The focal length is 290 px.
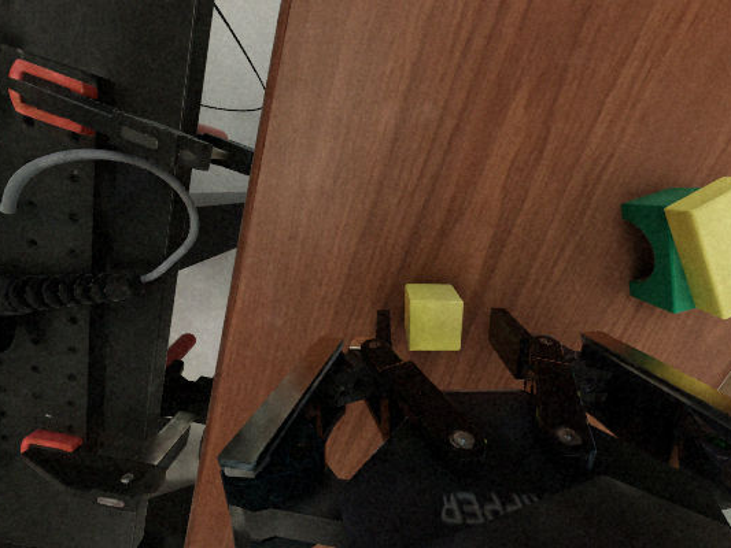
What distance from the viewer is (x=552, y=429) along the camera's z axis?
0.068 meters

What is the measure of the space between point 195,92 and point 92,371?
0.224m

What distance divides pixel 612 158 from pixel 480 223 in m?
0.079

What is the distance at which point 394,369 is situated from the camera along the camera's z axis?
0.316 feet

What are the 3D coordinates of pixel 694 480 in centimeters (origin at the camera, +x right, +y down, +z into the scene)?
(7.7, 4.8, 6.1)

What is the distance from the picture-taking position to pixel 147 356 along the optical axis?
0.811ft

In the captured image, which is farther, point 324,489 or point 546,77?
point 546,77

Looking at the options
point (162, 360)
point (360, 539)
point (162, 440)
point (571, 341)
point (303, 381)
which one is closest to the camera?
point (360, 539)

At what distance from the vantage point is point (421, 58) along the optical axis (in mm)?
143

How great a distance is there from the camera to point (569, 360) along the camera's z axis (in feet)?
0.360

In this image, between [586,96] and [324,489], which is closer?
[324,489]

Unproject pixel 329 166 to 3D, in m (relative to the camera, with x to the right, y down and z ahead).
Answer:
(-0.018, -0.059, 0.161)

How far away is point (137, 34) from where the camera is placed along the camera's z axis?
18.3 cm

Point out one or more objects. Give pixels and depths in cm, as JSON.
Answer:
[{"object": "green arch block", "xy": [653, 291], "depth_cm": 14.9}, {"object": "yellow cube building block", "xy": [436, 326], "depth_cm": 15.1}]

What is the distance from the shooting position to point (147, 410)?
10.36 inches

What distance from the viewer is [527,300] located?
175 millimetres

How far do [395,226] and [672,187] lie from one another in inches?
6.28

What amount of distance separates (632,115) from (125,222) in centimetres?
32.0
